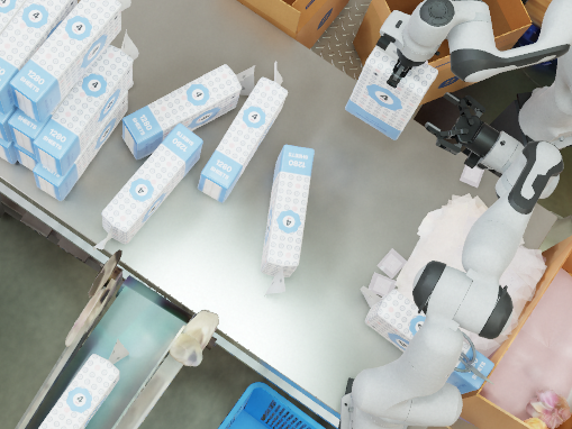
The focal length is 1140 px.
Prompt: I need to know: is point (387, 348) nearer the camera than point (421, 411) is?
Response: Nope.

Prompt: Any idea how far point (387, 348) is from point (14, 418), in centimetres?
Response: 131

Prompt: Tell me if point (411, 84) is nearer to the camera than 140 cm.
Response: Nope.

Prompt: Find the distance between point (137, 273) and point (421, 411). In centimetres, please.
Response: 84

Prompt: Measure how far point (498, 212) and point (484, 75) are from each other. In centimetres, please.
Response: 30

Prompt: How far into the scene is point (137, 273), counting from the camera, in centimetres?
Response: 298

